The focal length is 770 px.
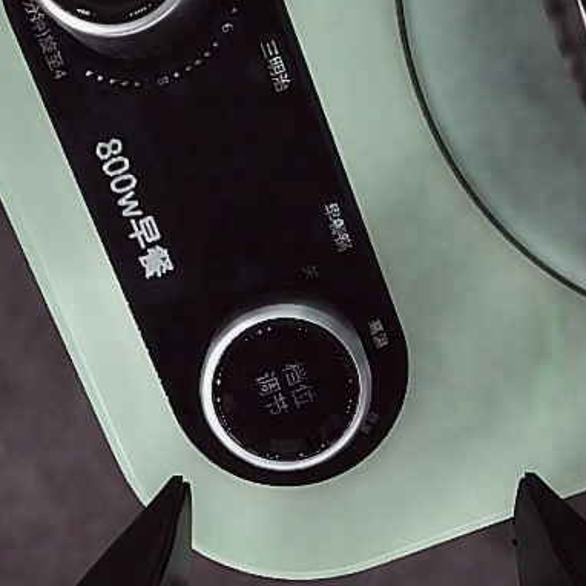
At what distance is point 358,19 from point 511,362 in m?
0.08

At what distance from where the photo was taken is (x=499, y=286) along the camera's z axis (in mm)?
161

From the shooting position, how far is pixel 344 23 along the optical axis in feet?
0.51

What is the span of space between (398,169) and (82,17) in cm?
6.6

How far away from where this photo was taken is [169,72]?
15.5 centimetres

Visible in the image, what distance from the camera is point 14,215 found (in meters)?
0.16

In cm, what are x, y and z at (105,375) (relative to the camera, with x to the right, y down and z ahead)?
(-4.0, 1.7, 16.3)

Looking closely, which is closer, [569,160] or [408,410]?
[569,160]

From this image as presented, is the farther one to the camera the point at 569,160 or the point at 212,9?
the point at 212,9

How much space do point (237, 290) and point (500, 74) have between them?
0.08 meters

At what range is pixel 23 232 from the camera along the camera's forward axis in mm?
159

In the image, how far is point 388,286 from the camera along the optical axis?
161mm

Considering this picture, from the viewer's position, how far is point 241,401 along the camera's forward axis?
14.5 cm

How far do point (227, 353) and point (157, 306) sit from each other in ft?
0.08

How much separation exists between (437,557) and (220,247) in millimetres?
128

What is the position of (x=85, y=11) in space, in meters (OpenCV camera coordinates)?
(-0.035, -0.048, 0.134)

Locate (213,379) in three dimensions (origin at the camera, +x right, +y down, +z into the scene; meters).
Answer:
(-0.015, 0.016, 0.144)

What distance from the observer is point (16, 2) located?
15.3 cm

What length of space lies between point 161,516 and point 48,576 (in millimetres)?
148

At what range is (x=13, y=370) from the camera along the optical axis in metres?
0.22
